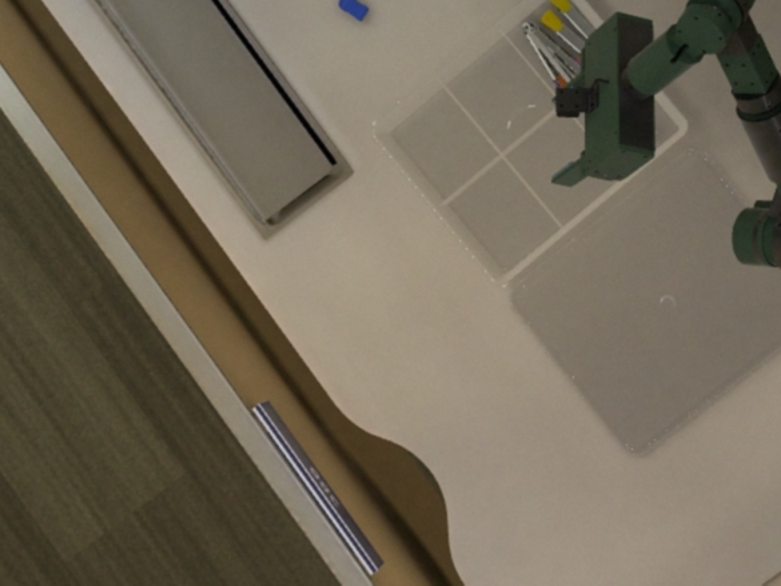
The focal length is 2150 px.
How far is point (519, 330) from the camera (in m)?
2.591
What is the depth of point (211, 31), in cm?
264.1
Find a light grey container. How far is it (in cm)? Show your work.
Location: (626, 350)
Edge pixels: (600, 217), (732, 385)
Size in pixels = √((732 - 600)² + (385 - 217)²) = 214 px
True size ≈ 25.4 cm
Distance = focal length · true size / size in pixels = 2150 · 25.4 / 214 = 255.2 cm
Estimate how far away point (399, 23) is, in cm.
261.6
